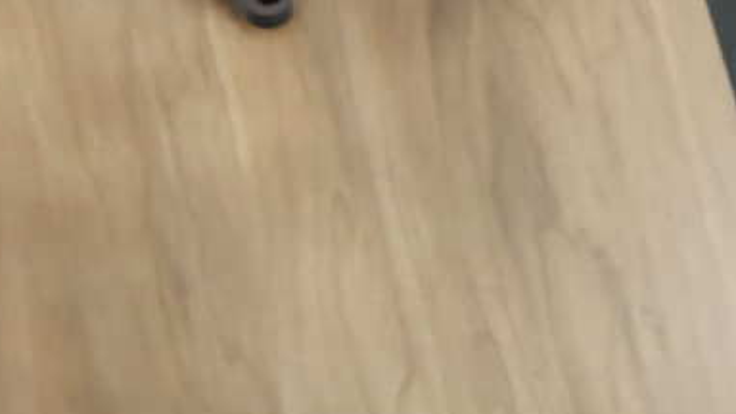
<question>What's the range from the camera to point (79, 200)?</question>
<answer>About 205 centimeters.</answer>
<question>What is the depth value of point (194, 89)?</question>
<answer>About 209 centimeters.</answer>
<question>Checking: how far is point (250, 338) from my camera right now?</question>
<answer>About 200 centimeters.</answer>
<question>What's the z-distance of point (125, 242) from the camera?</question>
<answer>About 203 centimeters.</answer>
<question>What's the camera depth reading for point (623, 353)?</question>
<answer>About 199 centimeters.</answer>
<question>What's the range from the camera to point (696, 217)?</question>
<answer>About 203 centimeters.</answer>
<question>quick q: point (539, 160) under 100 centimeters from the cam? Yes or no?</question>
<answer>No.</answer>
